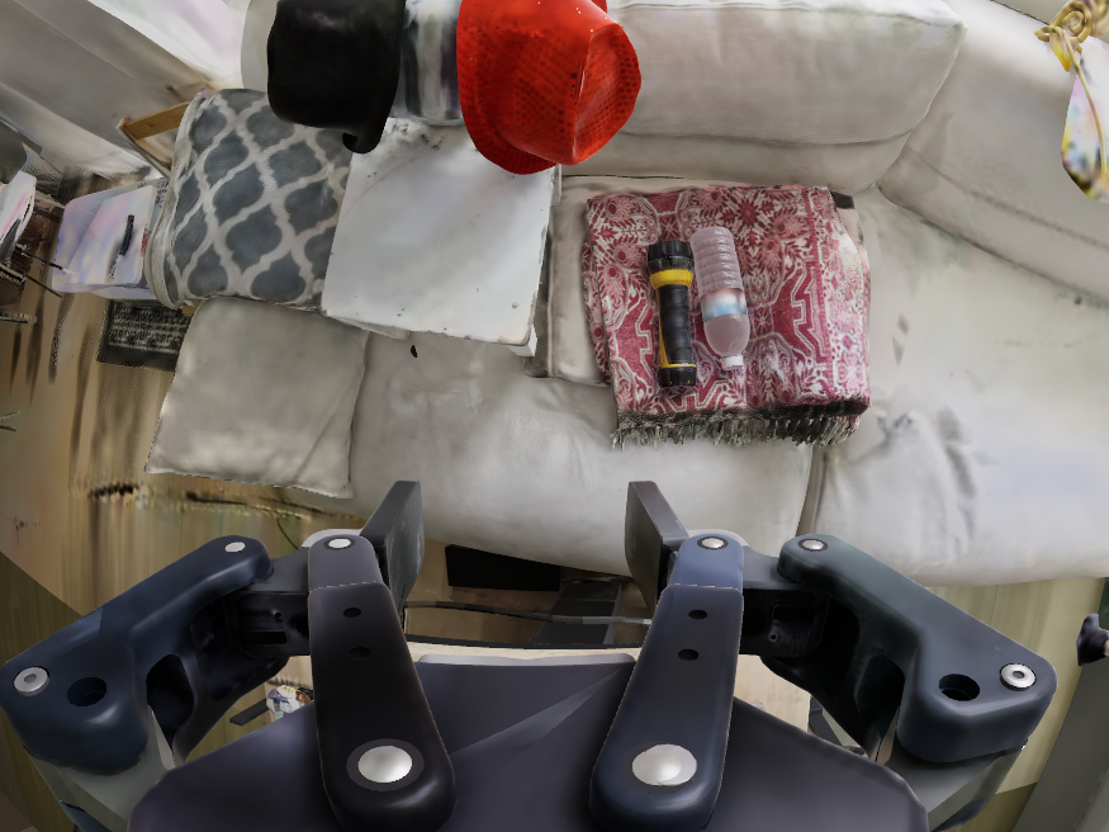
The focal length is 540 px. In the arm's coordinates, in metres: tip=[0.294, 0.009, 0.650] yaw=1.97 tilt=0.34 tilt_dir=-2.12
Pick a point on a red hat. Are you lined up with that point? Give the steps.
Red hat: at (553, 100)
Spot straight below the gripper: (616, 454)
Offset right in the picture ≈ -0.026 m
Offset up in the picture ≈ 0.307 m
Picture right, in the arm's axes = (cos(yaw), sin(yaw)) = (cos(1.97), sin(1.97)) = (-0.389, 0.921)
Picture up, in the arm's axes = (-sin(yaw), cos(yaw)) = (-0.921, -0.389)
Move = offset right × picture right + offset up × picture up = -0.026 × (-0.389, 0.921) + 0.307 × (-0.921, -0.389) = (-0.273, -0.143) m
Target = tip + move = (0.294, 0.009) + (-0.273, -0.143) = (0.021, -0.134) m
Distance to move = √((-0.273)² + (-0.143)²) = 0.308 m
Lined up (within 0.02 m)? 0.308 ≥ 0.02, so no
